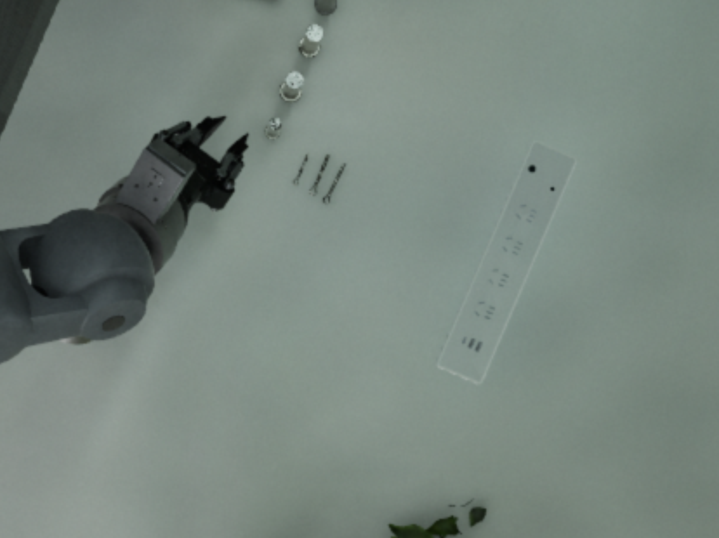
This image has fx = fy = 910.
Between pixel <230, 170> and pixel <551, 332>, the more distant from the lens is pixel <551, 332>.
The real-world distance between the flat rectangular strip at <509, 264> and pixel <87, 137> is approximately 51.3 cm.
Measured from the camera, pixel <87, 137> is 101.7 cm away.
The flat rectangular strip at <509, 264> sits 108.8 cm from the camera.
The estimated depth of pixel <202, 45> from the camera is 103.5 cm.
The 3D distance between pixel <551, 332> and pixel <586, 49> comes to 33.8 cm.
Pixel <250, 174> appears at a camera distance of 104.5 cm.
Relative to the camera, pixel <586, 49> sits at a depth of 110.1 cm.
